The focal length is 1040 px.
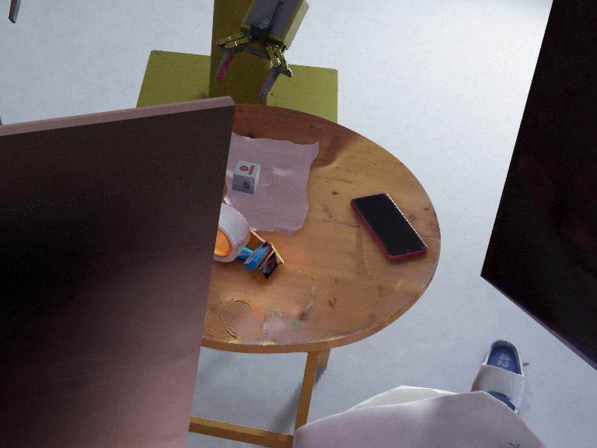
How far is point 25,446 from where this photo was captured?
98.8 cm

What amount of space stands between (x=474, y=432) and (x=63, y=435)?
952 millimetres

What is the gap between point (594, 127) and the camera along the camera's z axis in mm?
1804

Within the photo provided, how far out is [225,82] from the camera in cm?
243.9

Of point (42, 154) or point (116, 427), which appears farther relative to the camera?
point (116, 427)

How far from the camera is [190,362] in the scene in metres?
0.976

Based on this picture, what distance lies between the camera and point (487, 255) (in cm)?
215.2

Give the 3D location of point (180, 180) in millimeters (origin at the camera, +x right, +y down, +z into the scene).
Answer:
(-88, -33, 781)

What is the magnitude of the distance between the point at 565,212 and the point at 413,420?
0.489 meters

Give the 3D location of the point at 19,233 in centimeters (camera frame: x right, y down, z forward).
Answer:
(-20.6, 0.7, 76.3)

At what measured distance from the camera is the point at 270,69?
6.204 feet

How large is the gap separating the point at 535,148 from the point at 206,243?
3.951 feet

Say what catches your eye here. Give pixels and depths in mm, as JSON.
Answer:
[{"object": "smartphone", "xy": [379, 220], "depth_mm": 1889}, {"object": "tape dispenser", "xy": [256, 249], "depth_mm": 1757}, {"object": "small white box", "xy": [250, 174], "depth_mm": 1902}]

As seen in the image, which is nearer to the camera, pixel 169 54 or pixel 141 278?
pixel 141 278

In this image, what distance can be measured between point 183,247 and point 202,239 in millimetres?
17

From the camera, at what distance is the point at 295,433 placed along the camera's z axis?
1.813 meters

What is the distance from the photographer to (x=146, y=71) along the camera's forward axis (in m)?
2.680

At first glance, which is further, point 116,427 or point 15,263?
point 116,427
